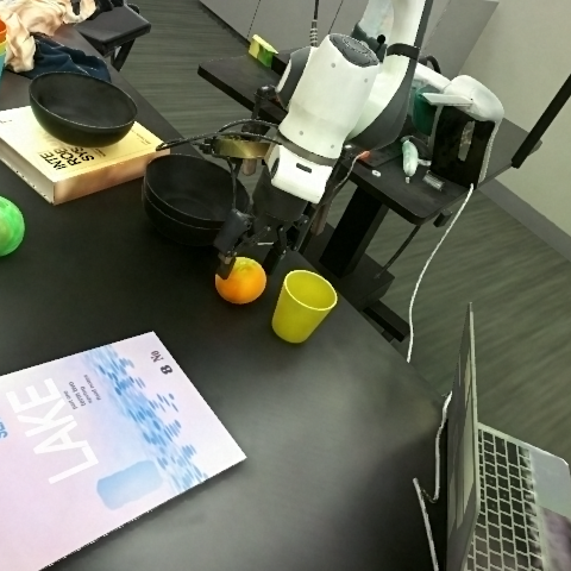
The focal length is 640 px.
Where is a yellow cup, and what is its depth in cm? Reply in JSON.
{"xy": [308, 292], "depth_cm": 91.9}
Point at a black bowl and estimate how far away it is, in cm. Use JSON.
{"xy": [108, 108], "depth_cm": 107.5}
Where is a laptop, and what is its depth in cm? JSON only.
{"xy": [493, 496], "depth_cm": 80.5}
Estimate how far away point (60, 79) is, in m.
1.040
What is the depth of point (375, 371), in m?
0.924
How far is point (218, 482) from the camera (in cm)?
70.3
